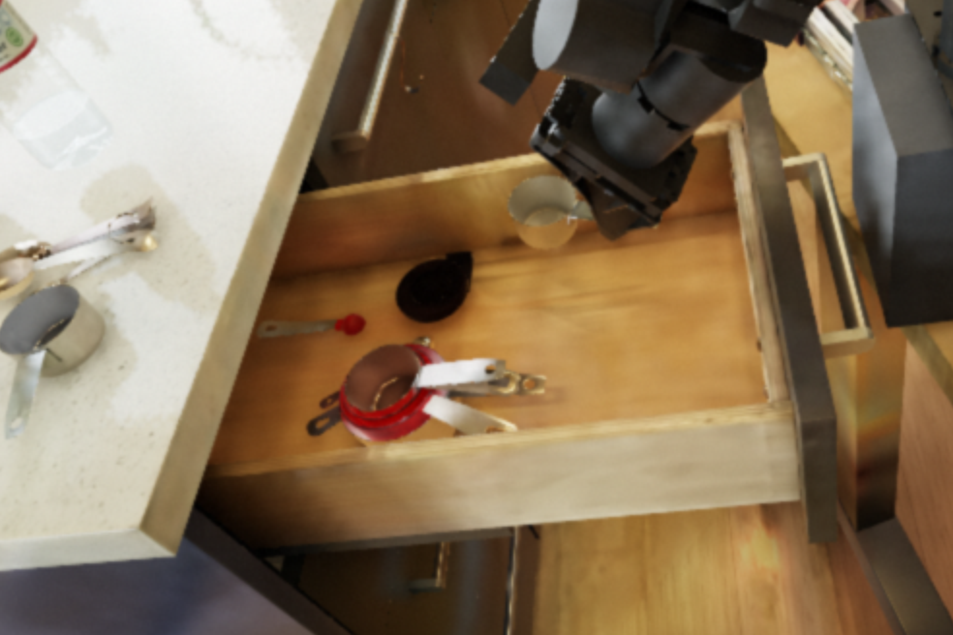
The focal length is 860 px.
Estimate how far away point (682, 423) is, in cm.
50.0
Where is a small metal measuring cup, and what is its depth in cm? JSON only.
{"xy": [545, 211], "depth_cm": 69.7}
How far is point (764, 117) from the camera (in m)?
0.612
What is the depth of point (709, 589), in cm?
129.0
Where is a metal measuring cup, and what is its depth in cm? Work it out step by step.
Pixel: (62, 347)
Endpoints: (0, 327), (55, 377)
Size in pixels = √((55 − 0)² + (377 − 327)²) = 74 px
Physical size ≈ 5.0 cm
Distance from the camera = focal length × physical size ÷ size in pixels = 860 × 5.0 ÷ 74 = 58.1 cm
